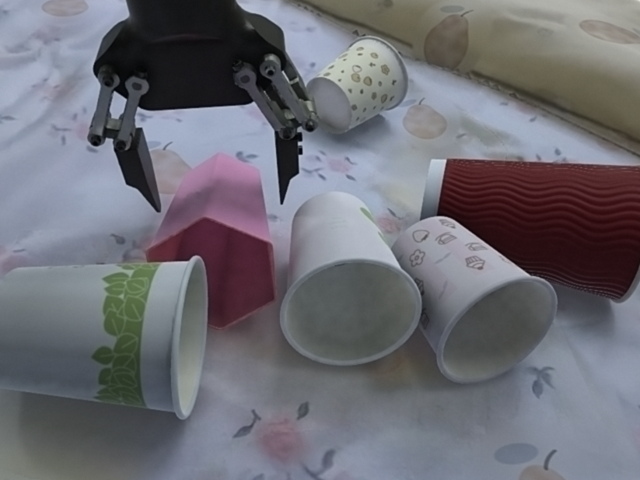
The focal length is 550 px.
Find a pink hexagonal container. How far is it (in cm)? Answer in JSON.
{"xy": [232, 254], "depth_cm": 35.0}
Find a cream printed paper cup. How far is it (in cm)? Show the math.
Location: (346, 103)
Opposite edges: (342, 54), (372, 117)
Size in the image = √((372 - 342)² + (117 - 54)²) = 70 px
Real size ≈ 6.0 cm
Depth = focal length · real size / size in the image = 550 · 6.0 / 70 = 47.1 cm
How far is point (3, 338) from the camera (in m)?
0.224
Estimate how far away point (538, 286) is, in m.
0.284
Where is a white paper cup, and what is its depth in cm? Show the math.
Location: (68, 346)
Opposite edges: (83, 399), (106, 264)
Size in the image = √((106 - 83)² + (399 - 264)²) = 137 px
Real size ≈ 5.7 cm
Depth = focal length · real size / size in the image = 550 · 5.7 / 137 = 22.9 cm
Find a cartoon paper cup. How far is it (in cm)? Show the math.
Location: (463, 327)
Opposite edges: (441, 216), (514, 365)
Size in the image = √((514 - 441)² + (365 - 216)²) = 166 px
Real size ≈ 9.0 cm
Depth = focal length · real size / size in the image = 550 · 9.0 / 166 = 29.8 cm
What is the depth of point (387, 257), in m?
0.272
